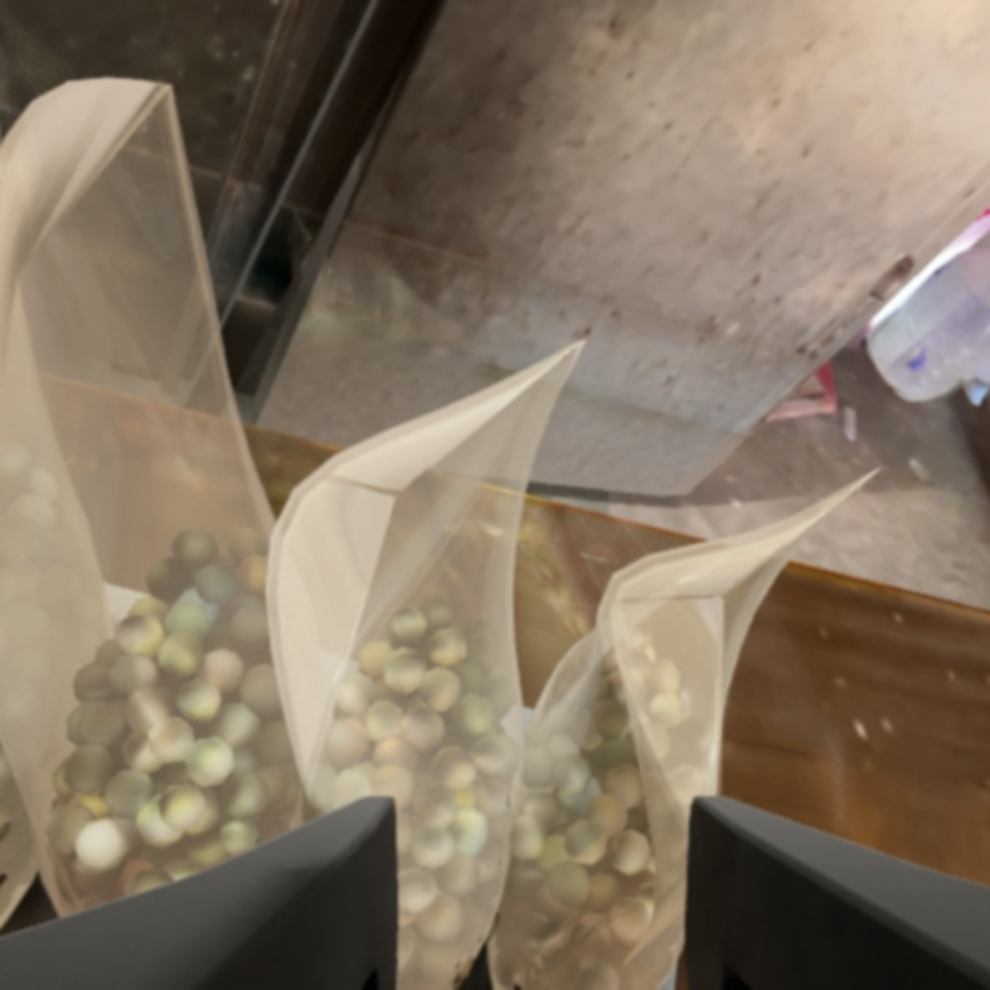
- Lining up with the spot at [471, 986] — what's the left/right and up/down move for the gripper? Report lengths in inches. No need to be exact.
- 0 inches left and 4 inches down
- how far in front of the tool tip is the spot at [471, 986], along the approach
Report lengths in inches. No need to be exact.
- 4 inches
